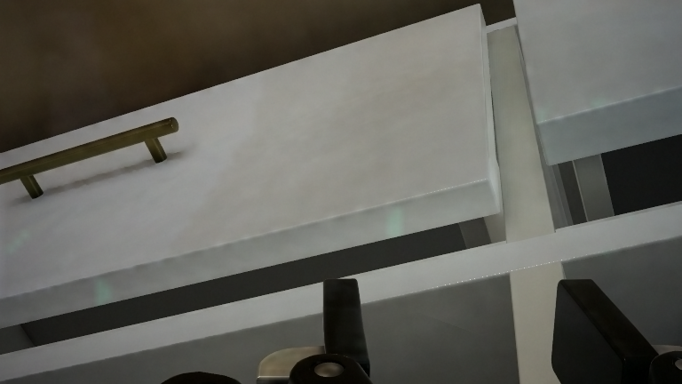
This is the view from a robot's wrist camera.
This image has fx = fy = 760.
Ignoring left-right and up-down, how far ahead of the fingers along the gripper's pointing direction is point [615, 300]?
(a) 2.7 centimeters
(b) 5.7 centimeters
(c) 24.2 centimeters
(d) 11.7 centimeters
(d) 11.7 centimeters

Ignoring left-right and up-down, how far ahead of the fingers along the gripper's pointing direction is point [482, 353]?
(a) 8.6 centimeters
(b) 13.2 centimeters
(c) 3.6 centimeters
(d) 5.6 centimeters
(b) 13.2 centimeters

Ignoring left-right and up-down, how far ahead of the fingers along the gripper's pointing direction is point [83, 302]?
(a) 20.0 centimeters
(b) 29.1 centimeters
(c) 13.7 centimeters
(a) 20.0 centimeters

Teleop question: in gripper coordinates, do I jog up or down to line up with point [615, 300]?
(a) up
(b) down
(b) down

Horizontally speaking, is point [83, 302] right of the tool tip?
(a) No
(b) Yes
(a) No

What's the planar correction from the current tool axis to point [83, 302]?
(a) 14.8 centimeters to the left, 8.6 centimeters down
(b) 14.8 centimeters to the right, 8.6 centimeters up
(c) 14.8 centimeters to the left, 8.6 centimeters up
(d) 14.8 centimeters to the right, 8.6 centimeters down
(a) 14.8 centimeters to the left, 8.6 centimeters down

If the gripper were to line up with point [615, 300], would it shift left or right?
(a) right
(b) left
(a) right

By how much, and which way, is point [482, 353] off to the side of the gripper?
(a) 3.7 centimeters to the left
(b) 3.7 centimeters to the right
(b) 3.7 centimeters to the right

